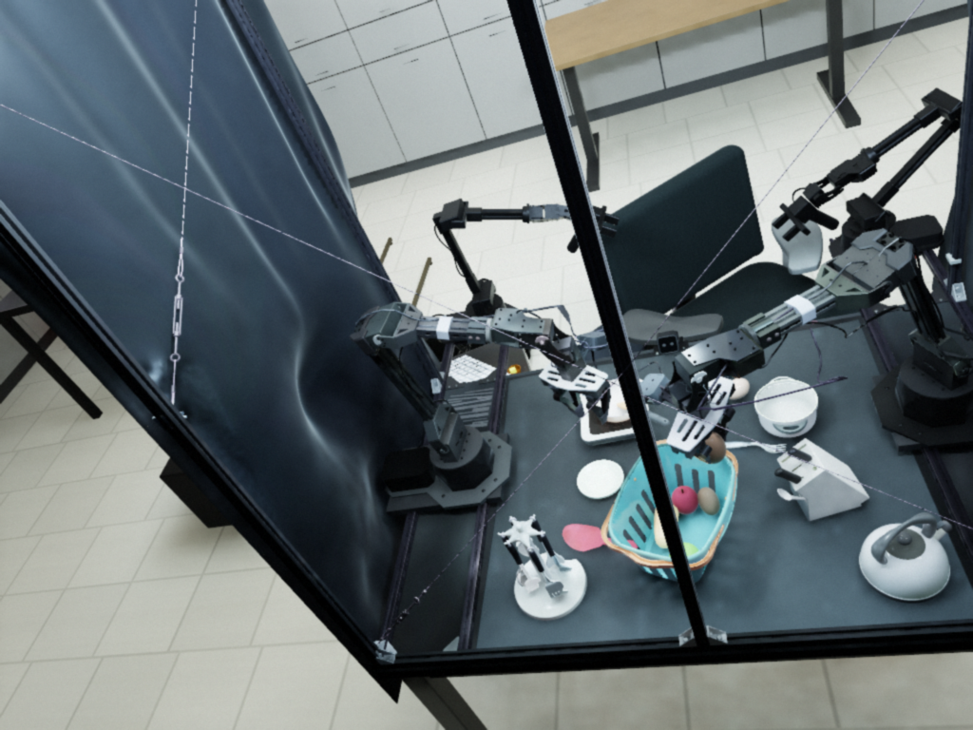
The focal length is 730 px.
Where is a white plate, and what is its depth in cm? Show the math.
Position in the image: (599, 483)
Endpoints: (579, 489), (621, 468)
Apparent size = √((621 - 579)² + (489 - 468)²) = 47 px
Actual size ≈ 9.8 cm
Depth = focal length · actual size / apparent size = 730 · 9.8 / 47 = 152.2 cm
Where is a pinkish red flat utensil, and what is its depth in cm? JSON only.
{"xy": [581, 540], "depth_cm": 143.0}
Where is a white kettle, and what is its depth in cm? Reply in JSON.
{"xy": [916, 578], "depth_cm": 111.6}
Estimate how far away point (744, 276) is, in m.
2.19
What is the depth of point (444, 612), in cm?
141.8
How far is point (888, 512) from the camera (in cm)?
126.4
